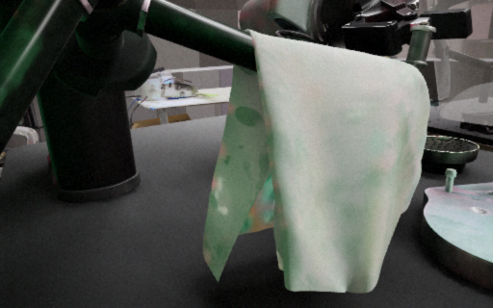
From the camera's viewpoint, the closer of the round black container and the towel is the towel.
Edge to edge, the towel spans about 0.134 m.
